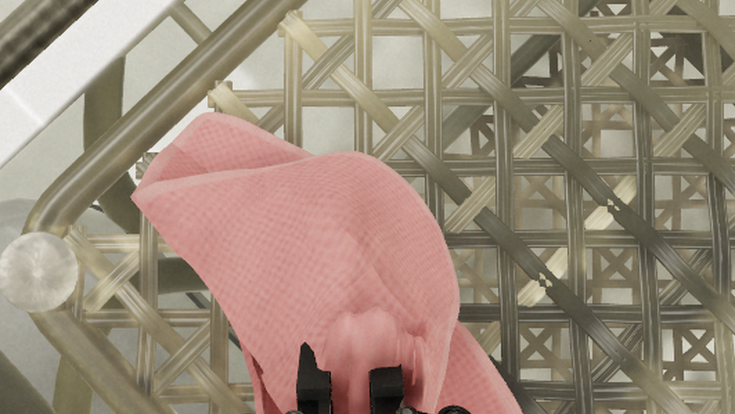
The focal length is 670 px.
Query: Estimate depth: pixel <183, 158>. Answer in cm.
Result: It's about 24.2 cm away.
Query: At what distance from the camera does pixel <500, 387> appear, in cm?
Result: 23.5 cm from the camera.
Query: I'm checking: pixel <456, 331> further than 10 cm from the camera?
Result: Yep
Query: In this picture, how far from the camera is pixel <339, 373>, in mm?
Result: Approximately 159 mm.
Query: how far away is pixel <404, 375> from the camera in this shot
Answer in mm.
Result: Maybe 164 mm.
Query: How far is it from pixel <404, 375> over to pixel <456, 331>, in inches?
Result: approx 3.0 in
